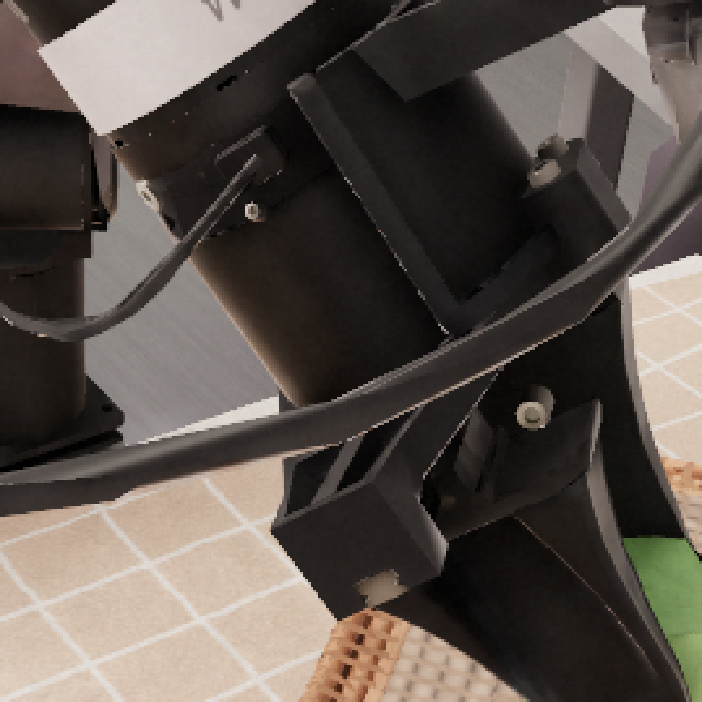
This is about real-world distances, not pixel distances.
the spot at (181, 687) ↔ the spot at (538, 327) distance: 48 cm.
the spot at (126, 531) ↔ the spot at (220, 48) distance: 46 cm.
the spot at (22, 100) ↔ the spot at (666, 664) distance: 43 cm.
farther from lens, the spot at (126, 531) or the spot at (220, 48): The spot at (126, 531).
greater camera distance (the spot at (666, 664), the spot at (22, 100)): The spot at (22, 100).
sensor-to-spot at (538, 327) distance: 19 cm.
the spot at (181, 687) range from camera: 65 cm.
